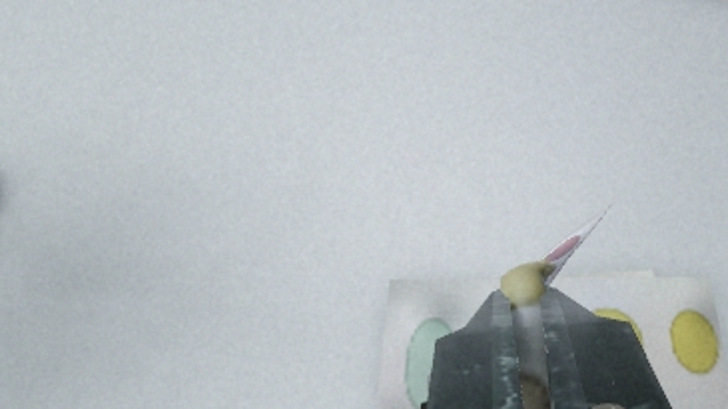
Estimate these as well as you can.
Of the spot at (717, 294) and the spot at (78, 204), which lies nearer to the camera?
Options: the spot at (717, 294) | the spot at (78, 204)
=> the spot at (717, 294)
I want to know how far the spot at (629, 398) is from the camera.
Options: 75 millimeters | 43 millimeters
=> 75 millimeters
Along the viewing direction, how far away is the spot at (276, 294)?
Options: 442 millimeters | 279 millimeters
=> 279 millimeters
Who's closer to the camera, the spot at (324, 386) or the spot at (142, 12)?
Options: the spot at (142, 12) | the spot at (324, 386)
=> the spot at (324, 386)
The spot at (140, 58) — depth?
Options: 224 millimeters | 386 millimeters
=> 386 millimeters
